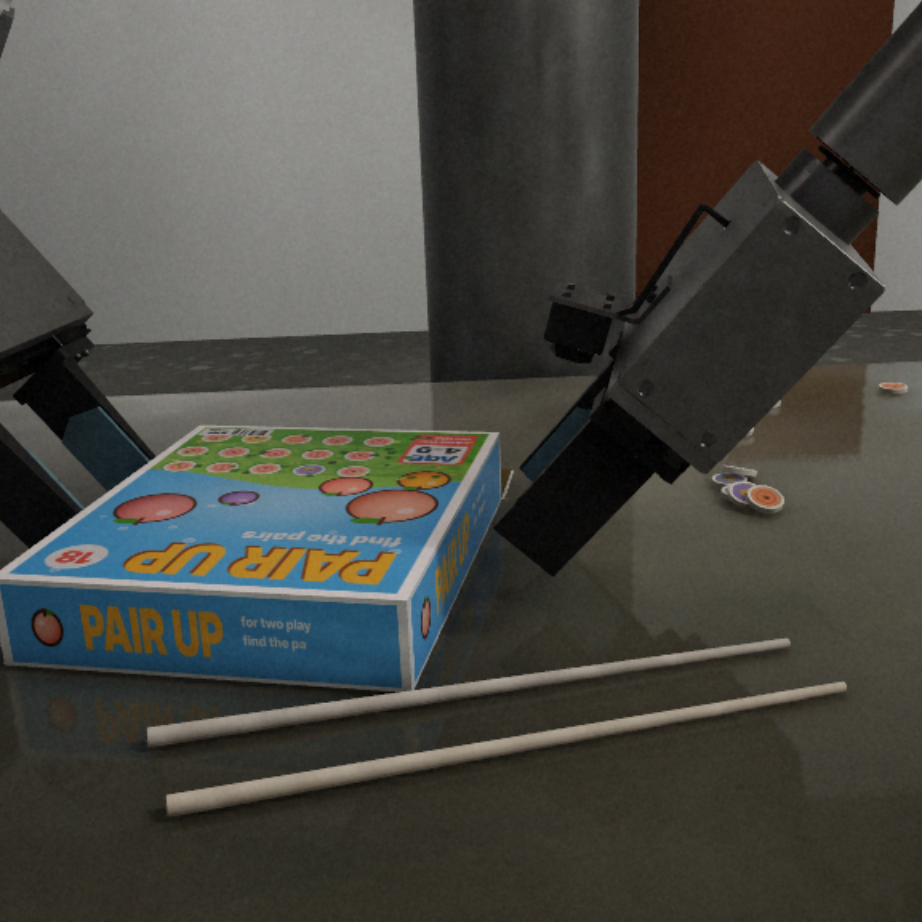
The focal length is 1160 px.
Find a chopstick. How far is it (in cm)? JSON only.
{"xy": [261, 789], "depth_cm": 33.3}
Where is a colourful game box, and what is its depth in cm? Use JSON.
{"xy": [148, 564], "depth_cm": 41.3}
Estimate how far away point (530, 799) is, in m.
0.332
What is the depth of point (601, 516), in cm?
43.7
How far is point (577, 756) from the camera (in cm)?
35.2
